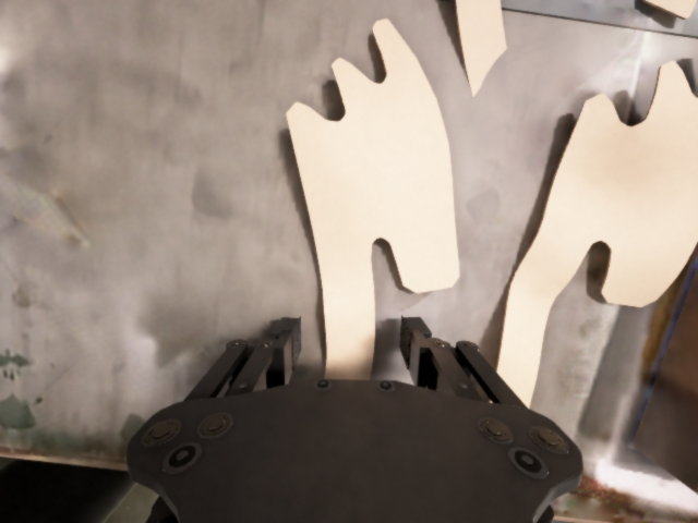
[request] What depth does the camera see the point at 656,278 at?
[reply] 12.5 cm
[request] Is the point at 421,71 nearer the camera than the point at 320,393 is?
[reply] no
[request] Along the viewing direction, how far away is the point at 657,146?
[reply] 11.6 cm
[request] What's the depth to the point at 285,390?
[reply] 6.7 cm
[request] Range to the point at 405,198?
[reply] 12.1 cm
